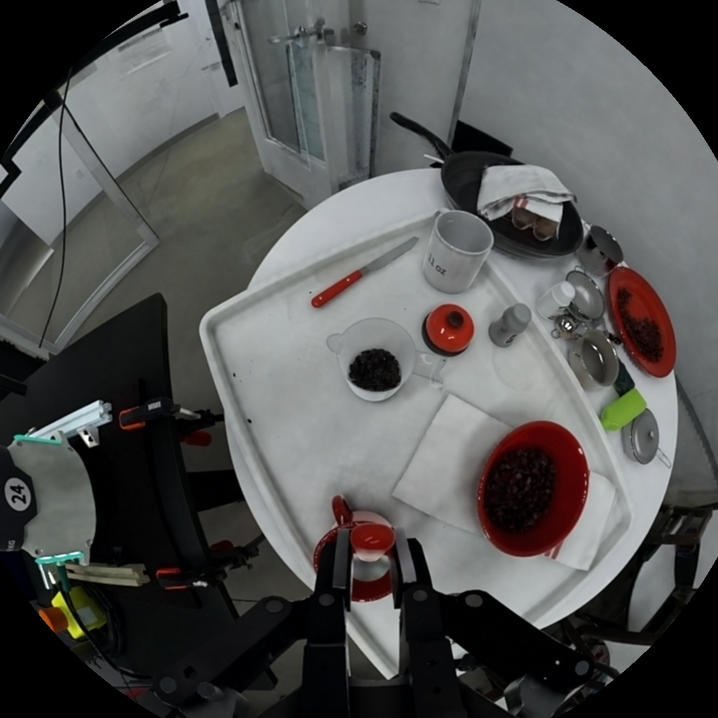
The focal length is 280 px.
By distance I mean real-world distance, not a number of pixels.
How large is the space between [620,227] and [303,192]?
4.567 feet

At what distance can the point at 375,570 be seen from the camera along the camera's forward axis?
20.7 cm

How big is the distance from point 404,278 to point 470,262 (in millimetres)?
112

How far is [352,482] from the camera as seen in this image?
319 mm

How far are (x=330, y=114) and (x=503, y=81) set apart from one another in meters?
0.58

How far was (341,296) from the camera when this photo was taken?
15.77 inches

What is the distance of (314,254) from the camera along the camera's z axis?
0.43 meters

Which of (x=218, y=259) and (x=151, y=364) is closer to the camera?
(x=151, y=364)

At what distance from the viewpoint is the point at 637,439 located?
0.29m

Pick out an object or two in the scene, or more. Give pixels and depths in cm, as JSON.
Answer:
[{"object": "white cloth", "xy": [529, 191], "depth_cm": 37.0}, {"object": "clear cup", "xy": [380, 337], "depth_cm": 33.3}, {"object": "red handled spoon", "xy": [365, 541], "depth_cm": 8.8}, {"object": "pot", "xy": [594, 369], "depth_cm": 35.9}, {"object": "red bowl", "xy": [562, 456], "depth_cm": 28.5}, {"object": "white mug", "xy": [465, 241], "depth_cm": 38.0}]

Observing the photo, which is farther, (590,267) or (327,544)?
(590,267)

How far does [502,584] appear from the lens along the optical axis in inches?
10.28

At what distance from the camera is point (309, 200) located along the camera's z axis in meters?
1.30

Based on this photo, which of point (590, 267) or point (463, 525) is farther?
point (590, 267)

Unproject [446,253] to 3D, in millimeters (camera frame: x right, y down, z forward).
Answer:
(109, -132, 326)

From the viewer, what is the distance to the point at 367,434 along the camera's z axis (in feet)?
1.11

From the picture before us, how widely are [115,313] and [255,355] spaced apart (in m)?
1.64

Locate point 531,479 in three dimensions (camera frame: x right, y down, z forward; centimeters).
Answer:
(22.5, 15.6, 29.6)
